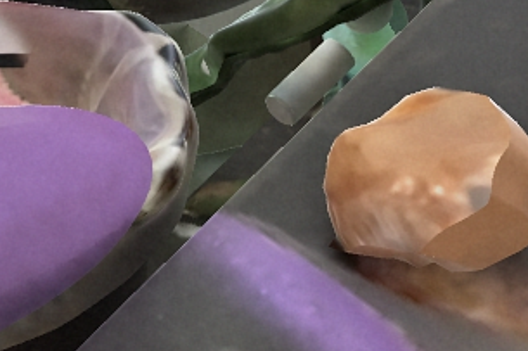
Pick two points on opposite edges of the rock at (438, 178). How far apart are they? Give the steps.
True size ≈ 6.3 cm
Edges: (425, 265), (452, 90)
Apparent size = sqrt((452 - 425)^2 + (265 - 90)^2) = 177 px
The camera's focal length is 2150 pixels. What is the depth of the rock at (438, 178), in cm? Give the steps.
Depth = focal length * true size / apparent size = 2150 * 6.3 / 177 = 76.5 cm
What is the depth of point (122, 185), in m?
0.748
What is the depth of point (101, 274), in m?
0.870
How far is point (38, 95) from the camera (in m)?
0.932
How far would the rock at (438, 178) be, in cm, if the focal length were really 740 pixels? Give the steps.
Depth = focal length * true size / apparent size = 740 * 6.3 / 177 = 26.3 cm
